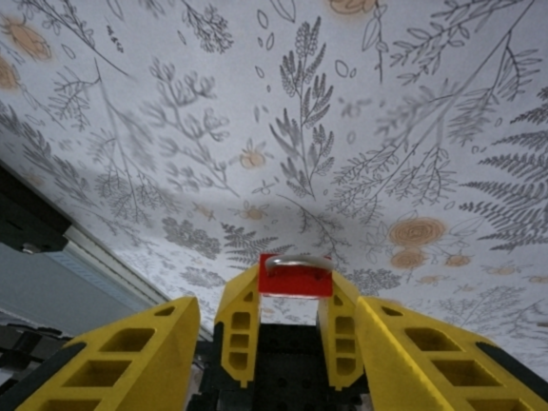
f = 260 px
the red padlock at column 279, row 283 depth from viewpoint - 134 mm
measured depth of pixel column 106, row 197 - 229 mm
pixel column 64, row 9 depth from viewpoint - 122 mm
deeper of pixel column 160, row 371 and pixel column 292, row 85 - pixel column 292, row 85
